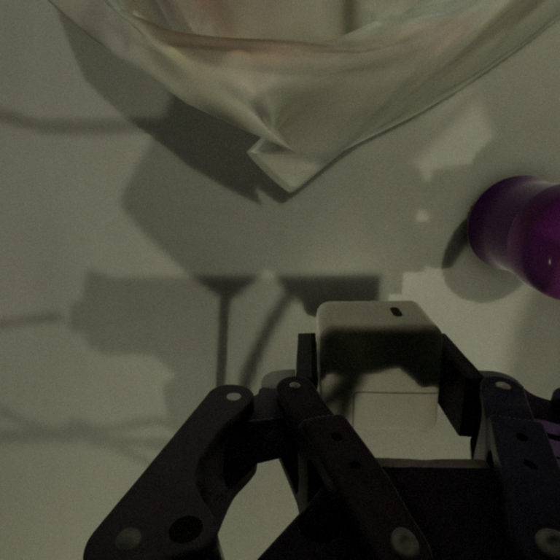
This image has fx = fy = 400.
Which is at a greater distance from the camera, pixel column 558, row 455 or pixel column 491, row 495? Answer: That would be pixel column 558, row 455.
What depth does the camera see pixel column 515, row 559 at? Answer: Maybe 0.069 m.
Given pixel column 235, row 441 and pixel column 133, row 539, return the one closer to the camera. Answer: Pixel column 133, row 539, I think.
